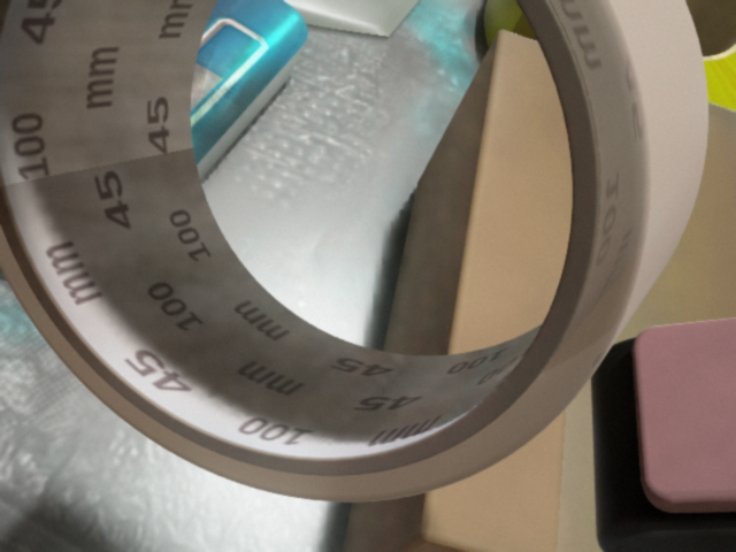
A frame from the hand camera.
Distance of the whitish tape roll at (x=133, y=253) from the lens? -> Looks like 13.3 centimeters.
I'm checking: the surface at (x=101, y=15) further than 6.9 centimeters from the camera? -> Yes
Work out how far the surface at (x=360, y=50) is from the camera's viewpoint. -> Maybe 35.0 centimeters.
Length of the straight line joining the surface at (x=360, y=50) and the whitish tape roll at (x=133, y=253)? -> About 23.9 centimeters.
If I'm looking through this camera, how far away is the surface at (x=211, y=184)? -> Depth: 29.8 centimeters.
